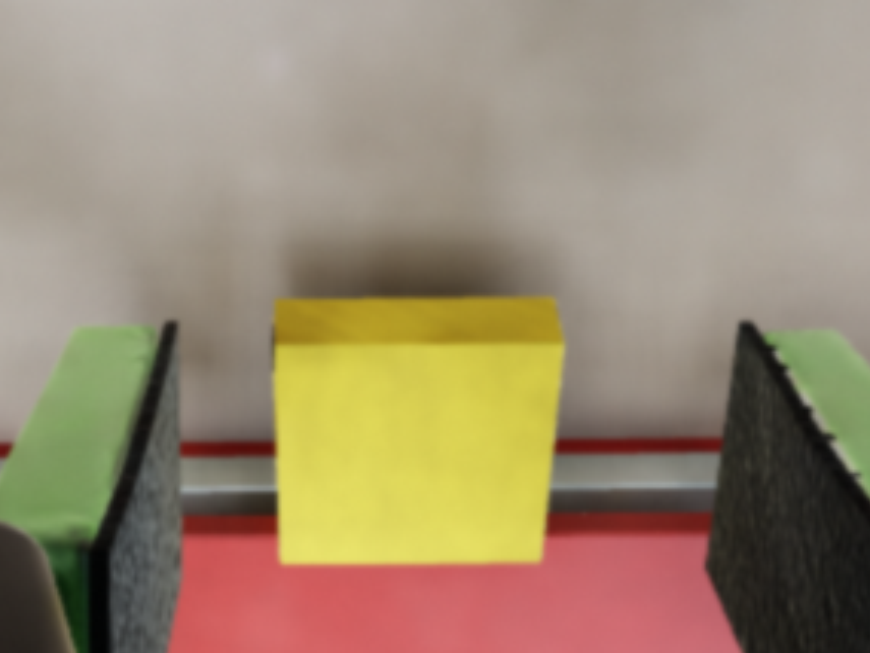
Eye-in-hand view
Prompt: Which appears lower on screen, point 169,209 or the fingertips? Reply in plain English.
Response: The fingertips are lower in the camera image.

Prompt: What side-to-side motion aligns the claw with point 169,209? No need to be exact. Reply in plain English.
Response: The left/right displacement of point 169,209 relative to the tool tip is 2 centimeters to the left.

